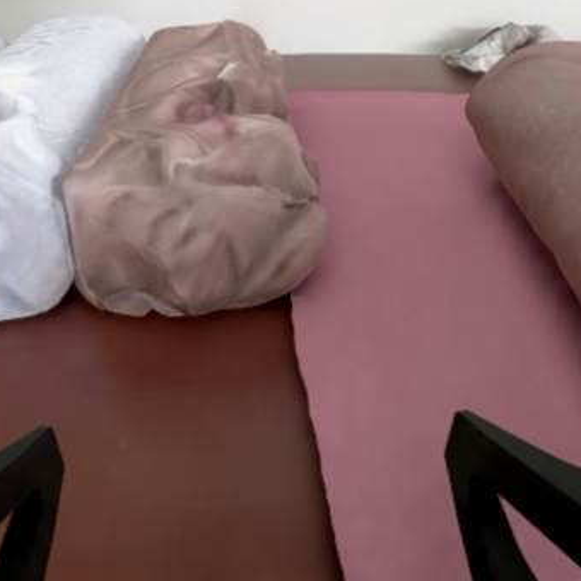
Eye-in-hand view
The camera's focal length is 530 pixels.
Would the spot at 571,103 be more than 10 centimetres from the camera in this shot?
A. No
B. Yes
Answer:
B
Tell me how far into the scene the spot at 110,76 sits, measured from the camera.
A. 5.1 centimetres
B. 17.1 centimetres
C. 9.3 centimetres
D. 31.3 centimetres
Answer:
D
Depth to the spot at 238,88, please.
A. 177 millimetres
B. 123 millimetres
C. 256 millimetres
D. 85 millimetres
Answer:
C
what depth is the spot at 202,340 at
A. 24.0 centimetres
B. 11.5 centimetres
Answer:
A
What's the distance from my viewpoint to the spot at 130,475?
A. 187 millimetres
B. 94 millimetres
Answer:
A
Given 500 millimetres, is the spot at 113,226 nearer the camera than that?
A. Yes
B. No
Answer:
A
